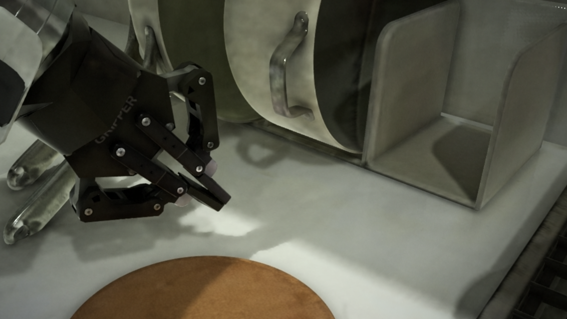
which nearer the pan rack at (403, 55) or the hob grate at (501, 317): the hob grate
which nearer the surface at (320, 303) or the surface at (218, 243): the surface at (320, 303)
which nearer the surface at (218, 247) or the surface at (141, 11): the surface at (218, 247)
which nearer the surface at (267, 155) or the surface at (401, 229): the surface at (401, 229)
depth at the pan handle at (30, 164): 57.0 centimetres
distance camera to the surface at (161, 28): 64.7 centimetres
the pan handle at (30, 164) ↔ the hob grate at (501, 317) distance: 43.3 centimetres
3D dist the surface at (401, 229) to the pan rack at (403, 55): 18.7 centimetres
